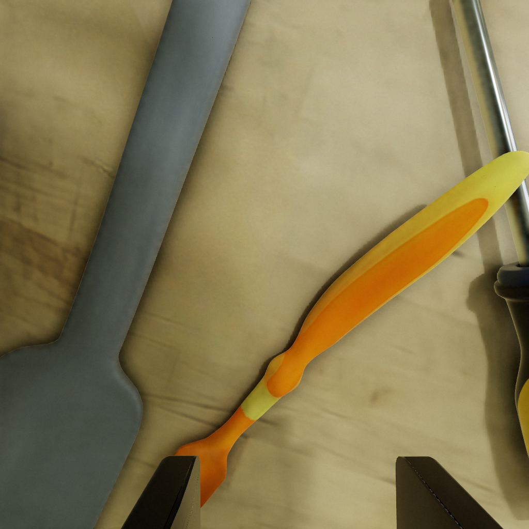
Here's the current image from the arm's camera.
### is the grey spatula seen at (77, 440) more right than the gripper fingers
no

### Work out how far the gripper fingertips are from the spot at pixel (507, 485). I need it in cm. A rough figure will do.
Around 11 centimetres, I'd say.

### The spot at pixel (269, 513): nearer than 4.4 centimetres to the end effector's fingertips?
no

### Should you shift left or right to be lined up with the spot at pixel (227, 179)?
Left, that's it.

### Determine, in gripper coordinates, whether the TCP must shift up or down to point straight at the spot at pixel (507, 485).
To aim directly at the spot at pixel (507, 485), the end effector must shift, in its own frame, down.

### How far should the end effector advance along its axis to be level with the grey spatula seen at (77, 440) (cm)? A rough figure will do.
5 centimetres ahead.

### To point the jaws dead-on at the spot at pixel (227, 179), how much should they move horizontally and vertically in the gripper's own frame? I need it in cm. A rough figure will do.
It's 2 centimetres to the left and 8 centimetres up in the gripper's frame.

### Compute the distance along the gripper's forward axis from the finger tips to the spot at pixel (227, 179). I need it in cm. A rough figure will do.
4 centimetres from the fingertips.

